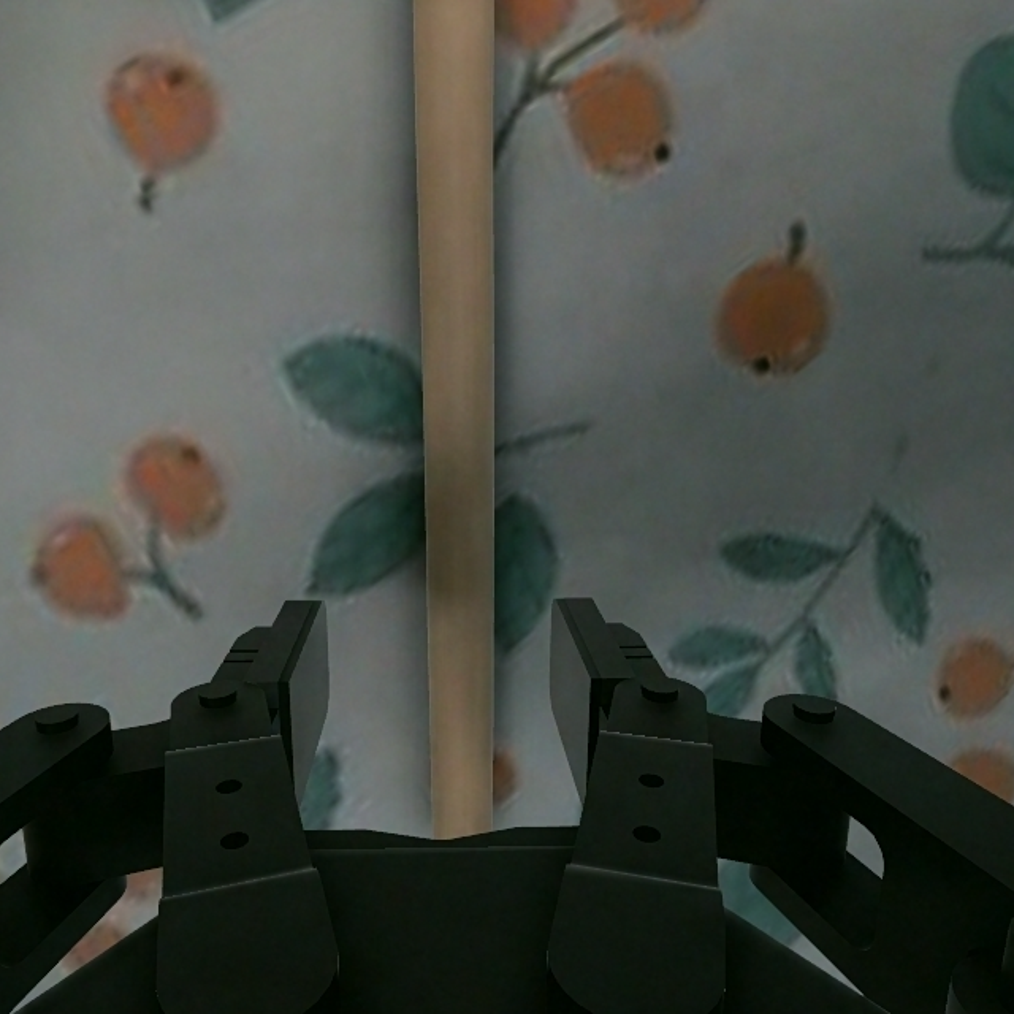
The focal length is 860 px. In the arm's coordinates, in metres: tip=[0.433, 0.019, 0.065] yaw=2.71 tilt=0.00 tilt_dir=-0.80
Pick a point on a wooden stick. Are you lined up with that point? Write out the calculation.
Wooden stick: pixel (453, 689)
Going straight down, the gripper lands at: (439, 592)
Offset right in the picture: about 0.003 m
Offset up in the picture: about -0.023 m
Picture right, in the arm's axes = (cos(yaw), sin(yaw)) = (cos(2.71), sin(2.71)) = (-0.908, 0.418)
Picture up, in the arm's axes = (-sin(yaw), cos(yaw)) = (-0.418, -0.908)
Move = offset right * picture right + offset up * picture up = 0.003 * (-0.908, 0.418) + (-0.023) * (-0.418, -0.908) = (0.007, 0.022) m
Target = tip + move = (0.433, 0.019) + (0.007, 0.022) = (0.440, 0.041) m
Length of the move = sqrt(0.007^2 + 0.022^2) = 0.023 m
Lined up (within 0.02 m)? 0.023 >= 0.02, so no
